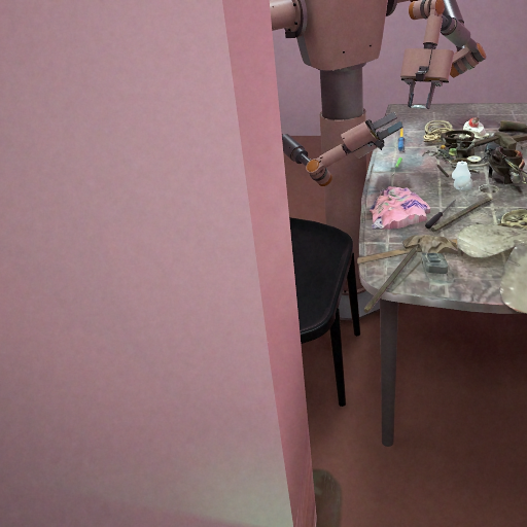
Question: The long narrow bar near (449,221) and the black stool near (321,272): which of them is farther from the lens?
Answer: The black stool.

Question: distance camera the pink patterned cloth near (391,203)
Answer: ~1.77 m.

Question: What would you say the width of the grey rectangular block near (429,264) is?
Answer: ~0.06 m.

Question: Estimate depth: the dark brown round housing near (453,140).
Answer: ~2.06 m.

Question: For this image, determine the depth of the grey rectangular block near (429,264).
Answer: ~1.50 m.

